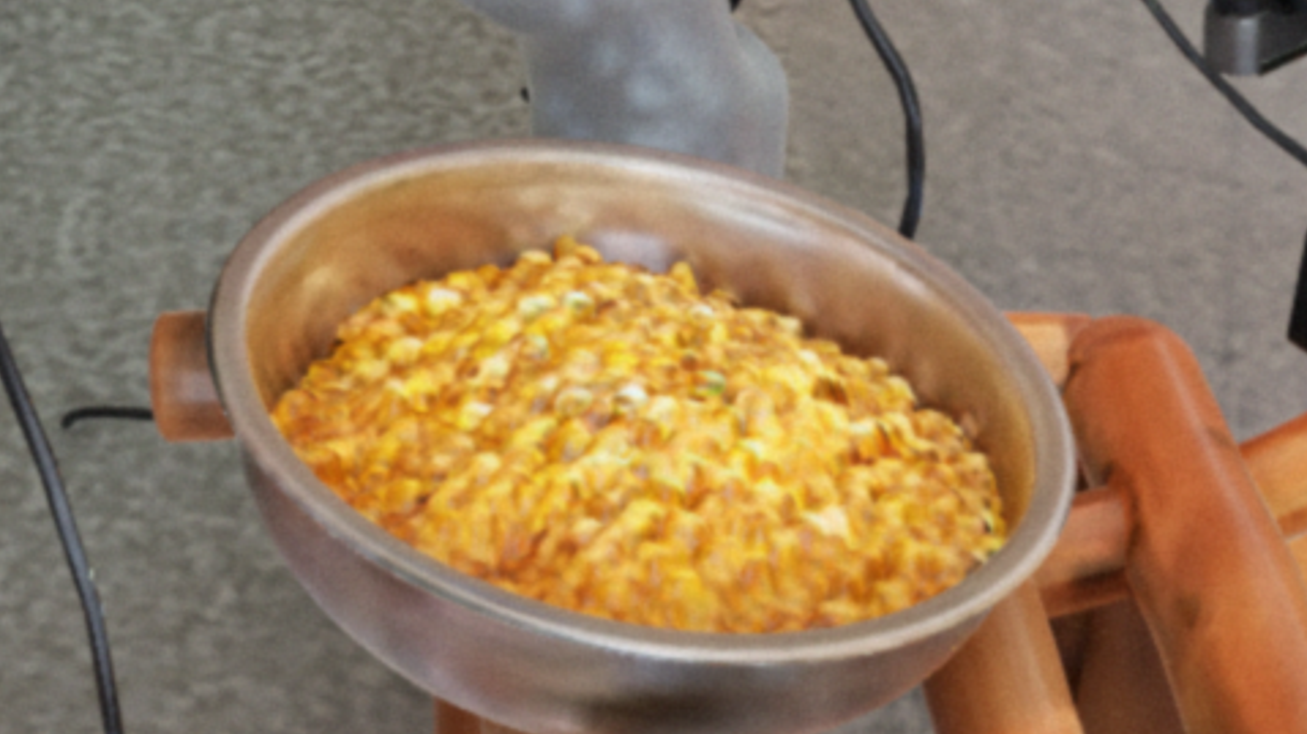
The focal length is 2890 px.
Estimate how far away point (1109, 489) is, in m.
0.835
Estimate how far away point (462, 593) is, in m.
0.665
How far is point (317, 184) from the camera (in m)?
0.798
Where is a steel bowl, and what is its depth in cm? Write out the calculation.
Position in the image: (568, 653)
Opposite edges: (207, 364), (1058, 534)
Size in pixels = sqrt((1058 - 207)**2 + (534 - 364)**2) = 868 px
Physical size ~ 21.8 cm
Depth = focal length * physical size / size in pixels = 2890 * 21.8 / 868 = 72.6 cm
